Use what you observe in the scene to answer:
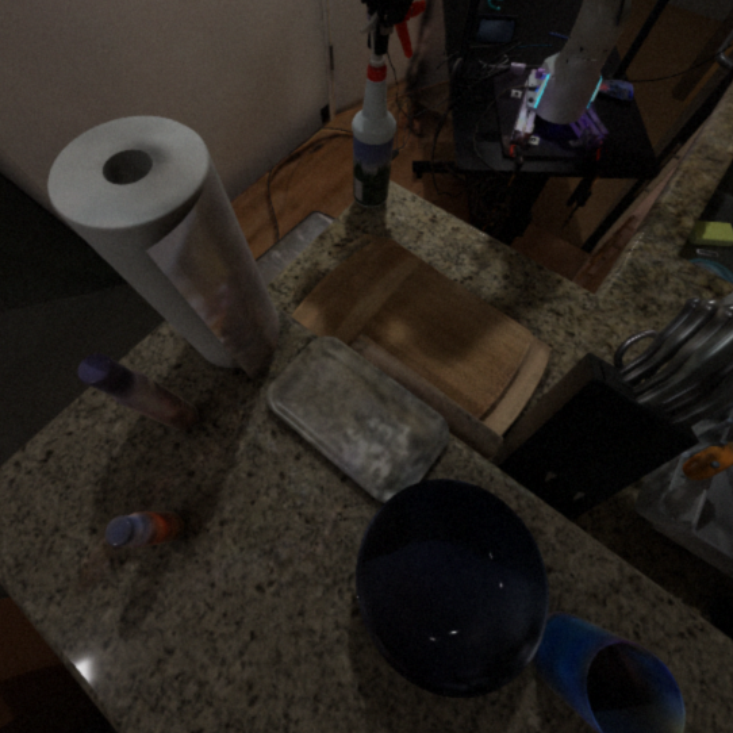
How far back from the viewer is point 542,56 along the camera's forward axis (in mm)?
1266

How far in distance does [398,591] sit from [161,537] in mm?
292

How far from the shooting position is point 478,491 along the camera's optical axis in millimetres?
400

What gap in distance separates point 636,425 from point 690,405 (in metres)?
0.065

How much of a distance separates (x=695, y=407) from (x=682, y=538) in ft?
0.868

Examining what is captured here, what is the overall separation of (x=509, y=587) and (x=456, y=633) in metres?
0.083

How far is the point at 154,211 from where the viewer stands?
10.91 inches

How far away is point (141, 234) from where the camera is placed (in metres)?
0.279

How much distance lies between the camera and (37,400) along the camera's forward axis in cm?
147.9

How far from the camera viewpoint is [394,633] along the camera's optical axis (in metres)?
0.372

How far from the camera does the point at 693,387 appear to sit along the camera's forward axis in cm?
42.7

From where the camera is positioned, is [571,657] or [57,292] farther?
[57,292]

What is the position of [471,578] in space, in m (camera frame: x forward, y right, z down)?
(0.417, 0.130, 0.268)

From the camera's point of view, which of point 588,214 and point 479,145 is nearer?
point 479,145

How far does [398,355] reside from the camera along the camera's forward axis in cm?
63.0

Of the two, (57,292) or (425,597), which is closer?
(425,597)

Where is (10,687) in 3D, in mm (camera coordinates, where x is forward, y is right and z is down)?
(639, -730, 659)
